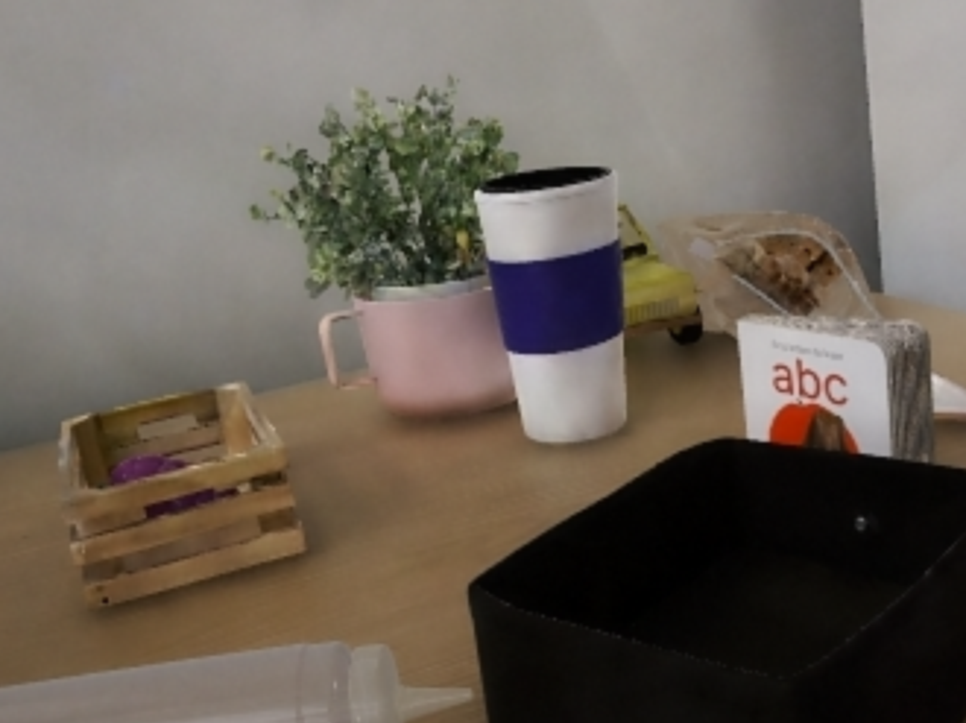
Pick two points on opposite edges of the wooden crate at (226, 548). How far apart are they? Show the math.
Physical size: about 10.7 cm
Edges: (64, 518), (286, 463)
Size in the image = sqrt((286 - 64)^2 + (518 - 463)^2) = 229 px
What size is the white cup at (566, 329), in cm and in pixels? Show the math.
Physical size: about 15.9 cm
Edges: (546, 190), (583, 441)
Size in the image = sqrt((583 - 546)^2 + (441 - 190)^2) = 254 px
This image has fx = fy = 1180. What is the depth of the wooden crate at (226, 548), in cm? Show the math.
Distance = focal length * physical size / size in the image = 1180 * 10.7 / 229 = 55.1 cm
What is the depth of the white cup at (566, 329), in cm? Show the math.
Distance = focal length * physical size / size in the image = 1180 * 15.9 / 254 = 73.9 cm
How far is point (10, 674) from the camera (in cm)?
53.4
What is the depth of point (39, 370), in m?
0.907
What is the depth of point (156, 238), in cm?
92.5
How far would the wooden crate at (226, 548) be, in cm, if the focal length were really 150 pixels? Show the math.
Distance = focal length * physical size / size in the image = 150 * 10.7 / 229 = 7.0 cm
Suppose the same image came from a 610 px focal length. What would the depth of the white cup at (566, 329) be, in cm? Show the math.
Distance = focal length * physical size / size in the image = 610 * 15.9 / 254 = 38.2 cm
